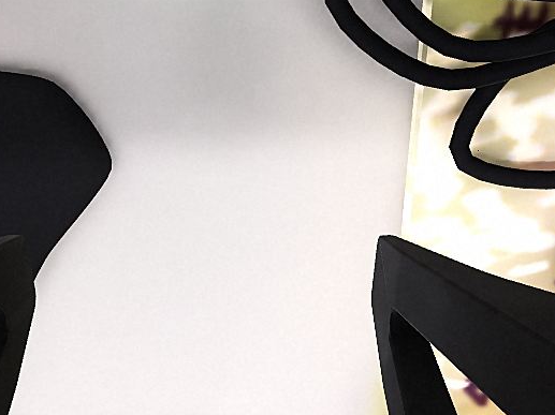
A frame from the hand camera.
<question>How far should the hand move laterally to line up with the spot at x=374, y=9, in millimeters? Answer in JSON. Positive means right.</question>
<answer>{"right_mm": 40}</answer>
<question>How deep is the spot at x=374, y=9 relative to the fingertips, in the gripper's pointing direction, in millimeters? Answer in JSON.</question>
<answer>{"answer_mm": 71}</answer>
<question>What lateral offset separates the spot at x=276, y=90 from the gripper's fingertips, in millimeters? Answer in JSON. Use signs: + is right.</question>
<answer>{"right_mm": 16}</answer>
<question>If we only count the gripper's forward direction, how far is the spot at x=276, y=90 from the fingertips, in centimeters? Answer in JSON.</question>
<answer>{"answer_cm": 7.2}</answer>
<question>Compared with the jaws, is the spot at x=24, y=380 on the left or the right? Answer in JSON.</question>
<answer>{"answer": "left"}</answer>
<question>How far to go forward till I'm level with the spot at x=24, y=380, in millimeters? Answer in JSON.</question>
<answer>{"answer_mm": 78}</answer>
